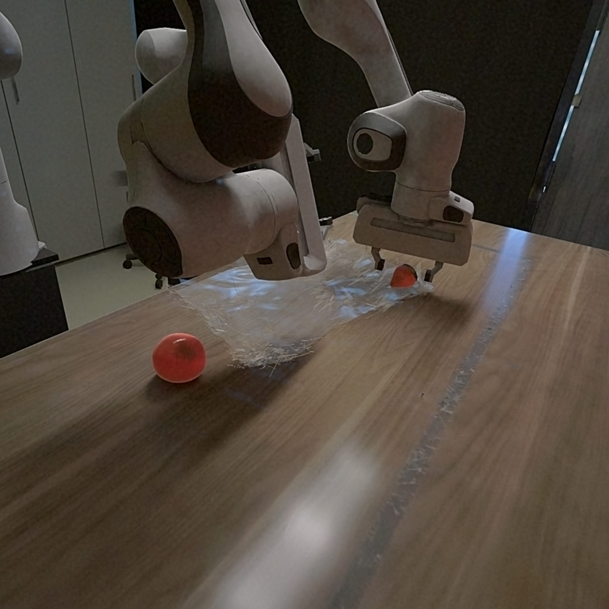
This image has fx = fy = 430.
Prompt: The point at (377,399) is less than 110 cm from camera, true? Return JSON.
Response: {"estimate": true}

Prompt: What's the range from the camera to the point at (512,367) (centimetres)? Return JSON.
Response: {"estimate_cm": 59.8}

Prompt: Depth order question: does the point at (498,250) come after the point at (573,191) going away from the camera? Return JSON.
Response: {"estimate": false}

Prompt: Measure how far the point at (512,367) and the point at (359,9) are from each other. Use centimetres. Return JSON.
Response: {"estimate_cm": 57.2}

